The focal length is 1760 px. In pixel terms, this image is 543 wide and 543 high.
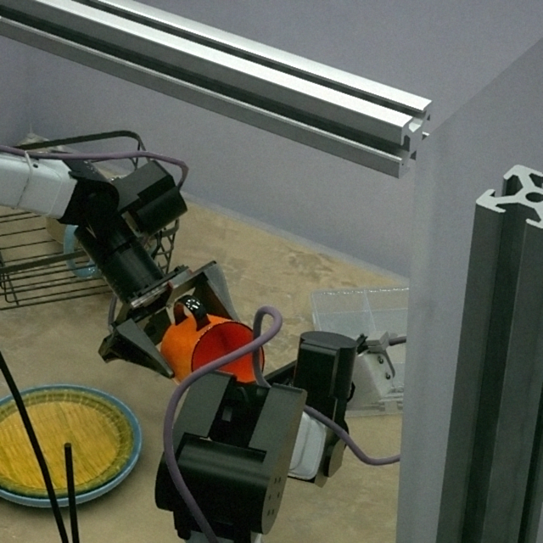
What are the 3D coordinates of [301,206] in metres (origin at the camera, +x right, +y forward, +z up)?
(0.040, 2.356, 0.087)

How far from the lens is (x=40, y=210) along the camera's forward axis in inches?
73.45

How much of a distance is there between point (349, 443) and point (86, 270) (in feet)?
2.280

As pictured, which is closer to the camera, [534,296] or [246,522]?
[534,296]

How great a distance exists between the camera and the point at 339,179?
2.294 meters

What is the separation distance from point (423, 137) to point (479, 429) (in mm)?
145

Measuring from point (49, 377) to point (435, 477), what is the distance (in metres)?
1.200

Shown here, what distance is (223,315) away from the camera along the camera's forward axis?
1.931 m

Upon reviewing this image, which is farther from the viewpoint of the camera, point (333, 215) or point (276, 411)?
point (333, 215)

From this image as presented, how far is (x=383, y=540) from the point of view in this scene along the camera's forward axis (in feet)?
6.222

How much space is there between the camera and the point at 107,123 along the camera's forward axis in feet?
8.167

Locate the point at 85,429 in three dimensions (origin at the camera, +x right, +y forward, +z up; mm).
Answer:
(-213, 2010, -181)

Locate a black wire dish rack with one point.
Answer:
[44,262]

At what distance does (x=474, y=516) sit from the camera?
89.1cm

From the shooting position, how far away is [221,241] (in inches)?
92.45

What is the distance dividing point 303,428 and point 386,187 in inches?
29.64

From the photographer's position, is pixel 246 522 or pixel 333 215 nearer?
pixel 246 522

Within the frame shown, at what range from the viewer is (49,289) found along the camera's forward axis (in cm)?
225.4
